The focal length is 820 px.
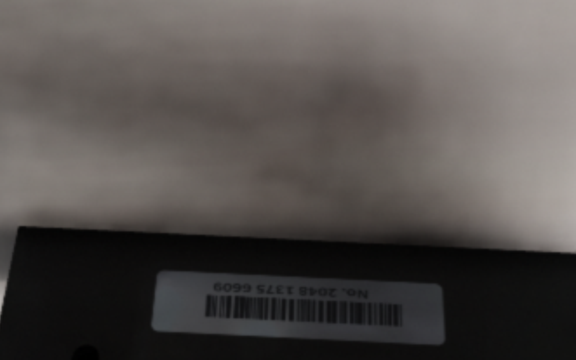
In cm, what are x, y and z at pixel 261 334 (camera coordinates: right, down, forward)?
(-0.4, 2.1, 11.2)

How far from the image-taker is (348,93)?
8.9 centimetres

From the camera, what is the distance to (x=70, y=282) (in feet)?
0.374

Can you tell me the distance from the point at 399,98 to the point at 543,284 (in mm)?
44

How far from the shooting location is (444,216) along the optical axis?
11.2 centimetres

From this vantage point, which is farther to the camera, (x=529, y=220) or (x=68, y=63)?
(x=529, y=220)

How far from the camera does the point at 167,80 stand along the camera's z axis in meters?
0.088

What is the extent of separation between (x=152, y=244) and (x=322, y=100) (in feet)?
0.133

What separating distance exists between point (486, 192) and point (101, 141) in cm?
4.9

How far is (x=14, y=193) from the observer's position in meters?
0.111

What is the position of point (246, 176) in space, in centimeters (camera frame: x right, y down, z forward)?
(-0.5, 0.0, 10.5)

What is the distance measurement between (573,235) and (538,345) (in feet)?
0.053

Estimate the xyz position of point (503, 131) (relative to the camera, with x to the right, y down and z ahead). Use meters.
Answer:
(0.024, -0.005, 0.094)

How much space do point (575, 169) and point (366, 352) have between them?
0.118 feet

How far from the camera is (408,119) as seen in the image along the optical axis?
93 mm

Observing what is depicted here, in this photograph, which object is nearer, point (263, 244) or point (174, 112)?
point (174, 112)

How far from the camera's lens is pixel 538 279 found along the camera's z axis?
0.386 ft

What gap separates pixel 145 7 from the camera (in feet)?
0.256

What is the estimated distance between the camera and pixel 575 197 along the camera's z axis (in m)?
0.107
